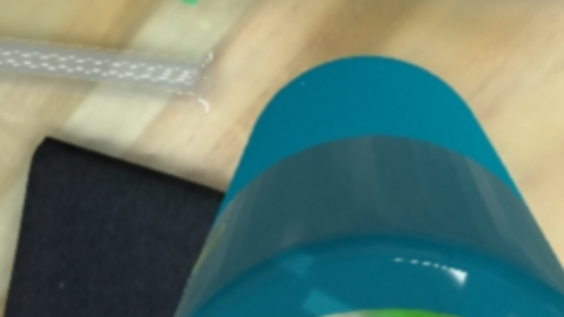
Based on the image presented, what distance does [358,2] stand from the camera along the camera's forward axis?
13.10 inches

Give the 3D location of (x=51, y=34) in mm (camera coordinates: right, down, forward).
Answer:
(-93, -50, 347)

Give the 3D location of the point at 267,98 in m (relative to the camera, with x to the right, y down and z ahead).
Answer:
(-0.006, -0.025, 0.347)

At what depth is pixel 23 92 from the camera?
35.5 cm

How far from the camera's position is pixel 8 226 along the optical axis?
0.37m

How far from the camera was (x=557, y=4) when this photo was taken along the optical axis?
0.33 meters

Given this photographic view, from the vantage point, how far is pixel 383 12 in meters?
0.33

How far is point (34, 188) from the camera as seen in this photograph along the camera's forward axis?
0.35m

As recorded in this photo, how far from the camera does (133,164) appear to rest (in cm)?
35.2

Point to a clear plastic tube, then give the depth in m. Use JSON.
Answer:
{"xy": [49, 75], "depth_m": 0.340}

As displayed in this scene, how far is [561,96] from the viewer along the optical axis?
0.34 metres
